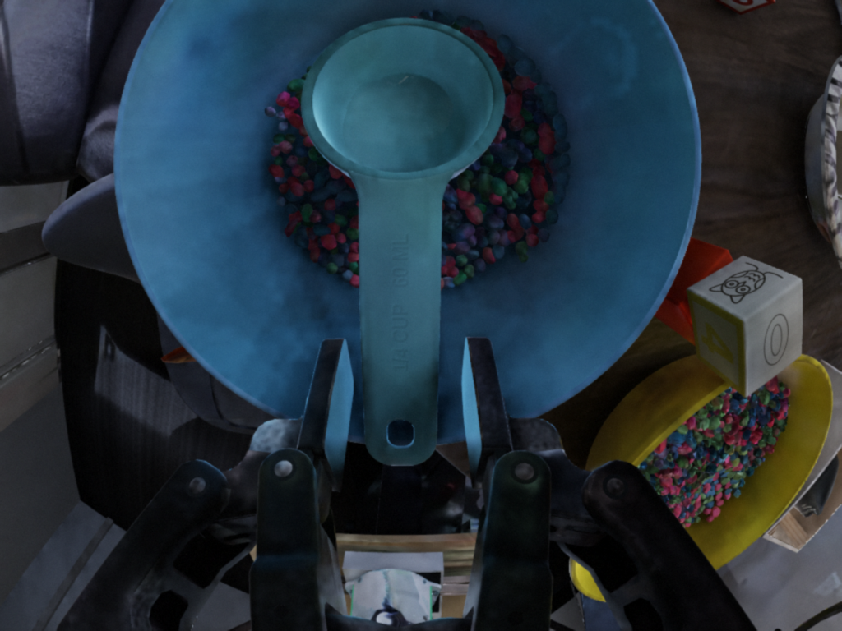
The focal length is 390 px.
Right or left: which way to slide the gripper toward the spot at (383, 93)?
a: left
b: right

a

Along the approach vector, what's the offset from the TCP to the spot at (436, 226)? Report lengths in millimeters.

15 millimeters

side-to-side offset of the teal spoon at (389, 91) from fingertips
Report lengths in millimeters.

Left 8 millimeters

